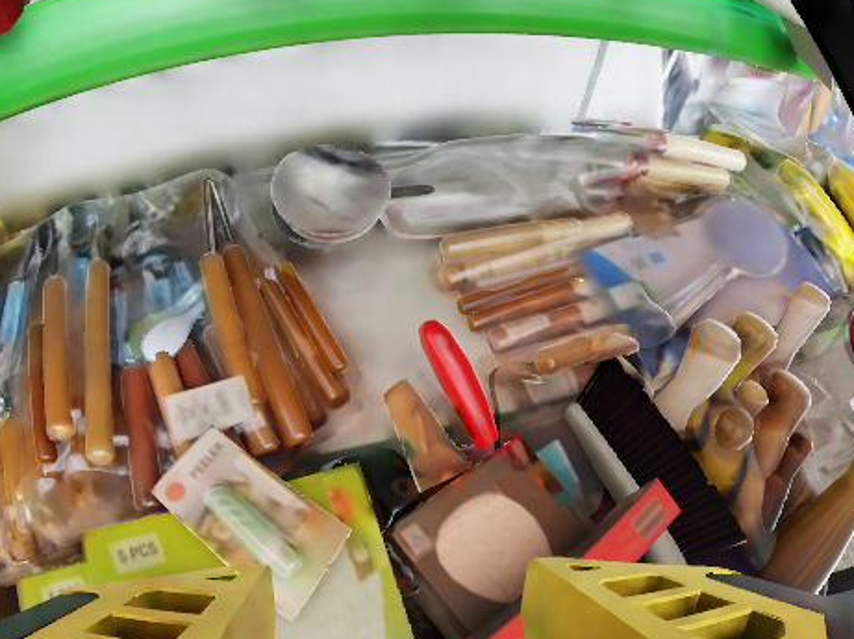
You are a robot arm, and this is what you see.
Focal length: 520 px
1. Before I do anything, I need to know how wide the steel ladle seen at (352, 182) is. Answer in centimeters.
About 9.5 cm.
2. What's the camera depth reading for the yellow packaged goods seen at (827, 230) in centimeters?
About 43.7 cm.
